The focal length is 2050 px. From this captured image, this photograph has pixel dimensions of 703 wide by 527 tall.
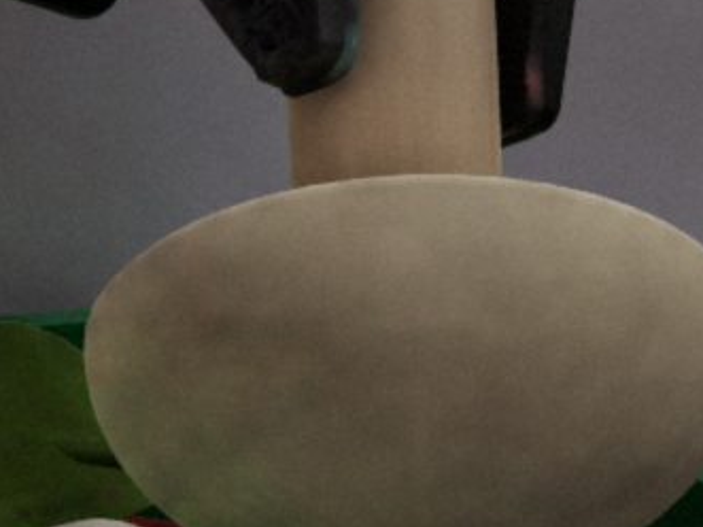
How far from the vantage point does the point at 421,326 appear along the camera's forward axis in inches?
8.16

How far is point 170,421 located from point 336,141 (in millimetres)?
41

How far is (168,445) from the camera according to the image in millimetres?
224

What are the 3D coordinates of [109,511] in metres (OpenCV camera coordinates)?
(-0.046, 0.047, 0.390)

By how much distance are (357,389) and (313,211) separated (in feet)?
0.06

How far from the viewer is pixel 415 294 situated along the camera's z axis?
207 mm

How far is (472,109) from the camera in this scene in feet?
0.80

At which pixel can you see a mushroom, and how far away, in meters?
(540, 336), 0.209 meters

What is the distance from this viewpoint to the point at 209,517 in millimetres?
231

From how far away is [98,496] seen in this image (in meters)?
0.39

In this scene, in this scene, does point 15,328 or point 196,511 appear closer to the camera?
point 196,511

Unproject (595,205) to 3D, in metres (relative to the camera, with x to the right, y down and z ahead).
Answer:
(0.025, -0.006, 0.213)

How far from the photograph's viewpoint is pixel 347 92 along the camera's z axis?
0.24m

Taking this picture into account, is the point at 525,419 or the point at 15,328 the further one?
the point at 15,328

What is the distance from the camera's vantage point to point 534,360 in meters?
0.21

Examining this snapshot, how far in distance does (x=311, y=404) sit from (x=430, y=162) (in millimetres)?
39
